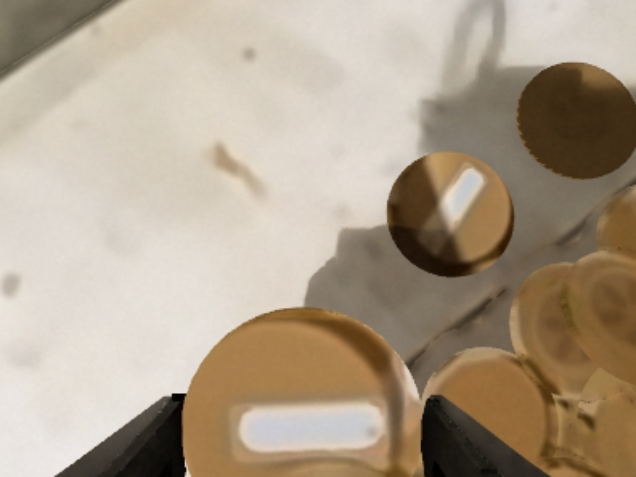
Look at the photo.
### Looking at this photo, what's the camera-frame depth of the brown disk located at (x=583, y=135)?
It's about 19.2 centimetres away.

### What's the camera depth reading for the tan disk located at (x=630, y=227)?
That's 18.6 centimetres.

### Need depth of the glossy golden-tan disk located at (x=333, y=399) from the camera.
The camera is 9.3 centimetres from the glossy golden-tan disk located at (x=333, y=399).

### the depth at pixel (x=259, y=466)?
It's about 9.2 centimetres away.

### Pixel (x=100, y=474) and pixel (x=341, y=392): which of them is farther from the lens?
That would be pixel (x=341, y=392).

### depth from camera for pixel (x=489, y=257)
Close to 17.9 centimetres.

